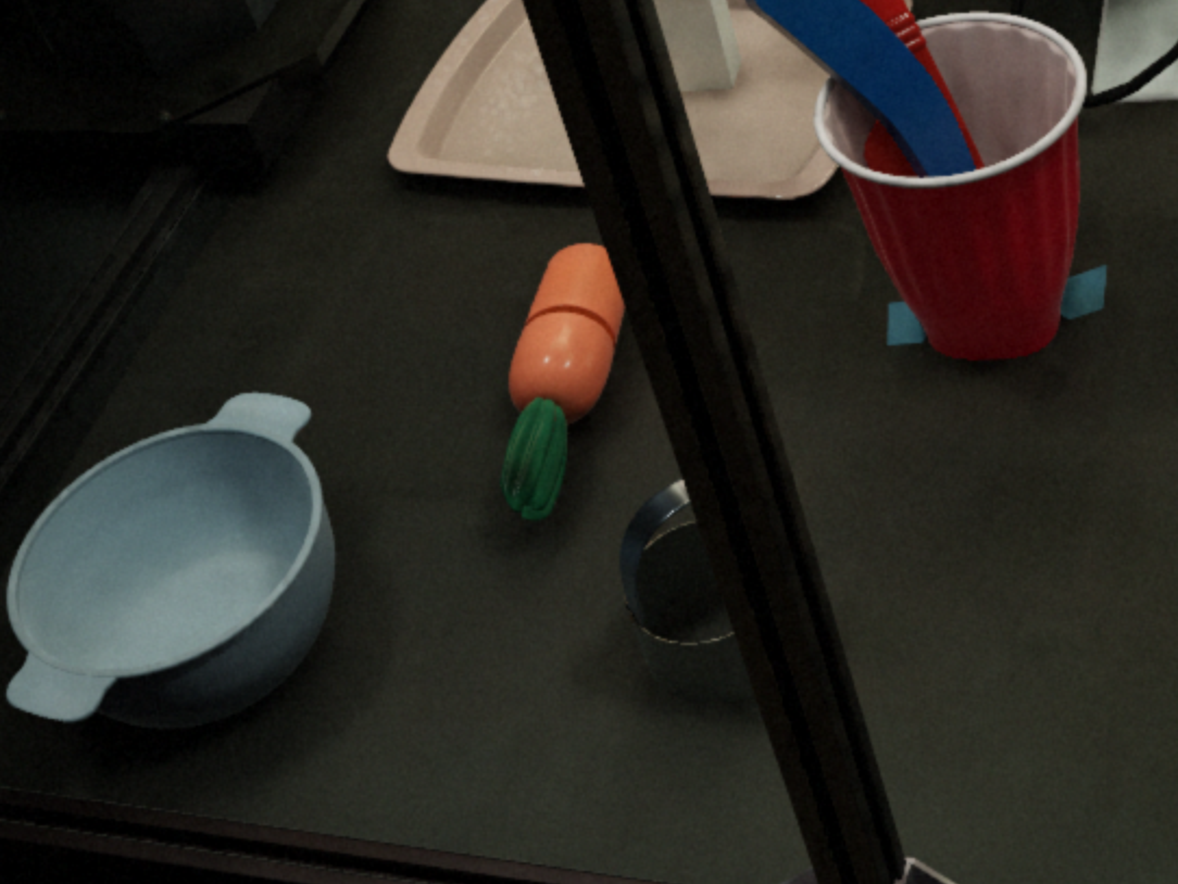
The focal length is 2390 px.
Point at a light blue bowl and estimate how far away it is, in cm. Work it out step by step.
Pixel: (216, 576)
Endpoints: (15, 560), (334, 560)
Size in pixels = 334 - 15 = 319 px
Actual size ≈ 12.3 cm
Depth = focal length * actual size / size in pixels = 2390 * 12.3 / 319 = 92.2 cm
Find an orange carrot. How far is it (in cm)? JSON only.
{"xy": [581, 357], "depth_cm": 92.7}
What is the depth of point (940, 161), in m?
0.893
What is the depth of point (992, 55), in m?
0.908
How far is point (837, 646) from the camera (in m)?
0.633
